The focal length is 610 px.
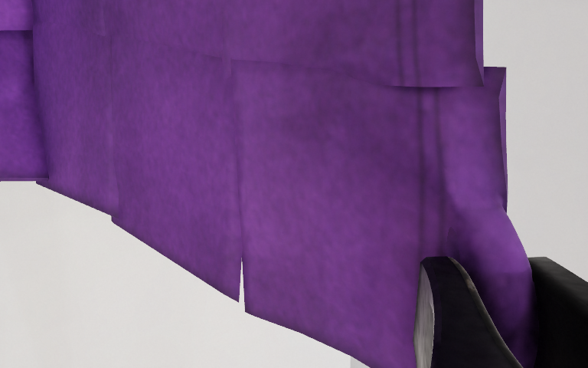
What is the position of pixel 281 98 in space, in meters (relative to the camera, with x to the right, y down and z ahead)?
(-0.003, -0.023, 0.165)

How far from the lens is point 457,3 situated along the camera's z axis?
130 millimetres

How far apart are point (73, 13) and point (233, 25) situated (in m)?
0.109

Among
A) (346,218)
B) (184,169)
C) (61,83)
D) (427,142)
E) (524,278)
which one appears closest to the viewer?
(524,278)

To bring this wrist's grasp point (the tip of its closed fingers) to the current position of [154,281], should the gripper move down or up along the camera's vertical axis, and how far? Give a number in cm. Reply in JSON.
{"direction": "down", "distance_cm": 5.3}

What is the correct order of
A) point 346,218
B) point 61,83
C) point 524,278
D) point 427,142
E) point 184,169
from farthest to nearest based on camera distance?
1. point 61,83
2. point 184,169
3. point 346,218
4. point 427,142
5. point 524,278

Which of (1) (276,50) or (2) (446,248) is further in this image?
(1) (276,50)

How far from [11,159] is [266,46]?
16.3 centimetres

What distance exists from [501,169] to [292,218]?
6.5cm

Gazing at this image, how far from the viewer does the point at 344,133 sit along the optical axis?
0.504 feet

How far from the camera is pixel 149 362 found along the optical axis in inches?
19.36

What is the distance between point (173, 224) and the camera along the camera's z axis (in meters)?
0.215

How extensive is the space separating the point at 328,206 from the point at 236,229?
0.040 m

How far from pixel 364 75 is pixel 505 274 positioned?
5.9 cm

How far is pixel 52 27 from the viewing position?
26.9cm

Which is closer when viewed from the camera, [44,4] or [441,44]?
[441,44]

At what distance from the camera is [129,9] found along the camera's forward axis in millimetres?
214

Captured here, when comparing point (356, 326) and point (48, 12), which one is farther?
point (48, 12)

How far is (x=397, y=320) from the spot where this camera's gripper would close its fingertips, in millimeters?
28

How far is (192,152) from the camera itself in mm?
200

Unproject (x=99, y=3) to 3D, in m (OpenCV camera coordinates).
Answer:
(-0.074, -0.068, 0.231)

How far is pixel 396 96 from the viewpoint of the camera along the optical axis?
0.141m

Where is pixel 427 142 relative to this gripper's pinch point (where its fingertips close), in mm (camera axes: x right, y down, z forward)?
(-9, -32, 7)

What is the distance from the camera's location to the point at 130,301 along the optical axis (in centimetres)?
46.4

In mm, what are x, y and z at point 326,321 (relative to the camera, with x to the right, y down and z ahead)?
(9, 39, 174)
